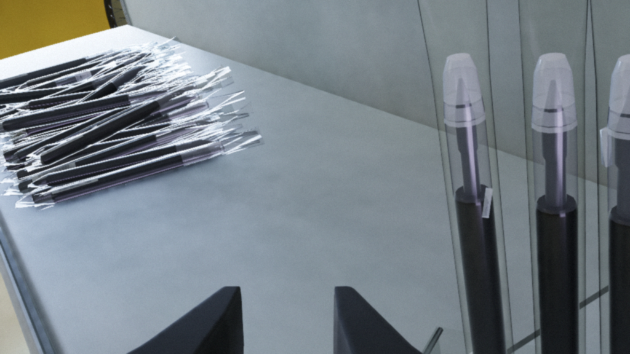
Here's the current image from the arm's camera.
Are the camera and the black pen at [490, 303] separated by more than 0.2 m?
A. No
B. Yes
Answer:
A. No
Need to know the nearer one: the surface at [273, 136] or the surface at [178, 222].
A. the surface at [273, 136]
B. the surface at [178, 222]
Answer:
B. the surface at [178, 222]
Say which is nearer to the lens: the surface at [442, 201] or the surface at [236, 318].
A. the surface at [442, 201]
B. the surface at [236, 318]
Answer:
B. the surface at [236, 318]
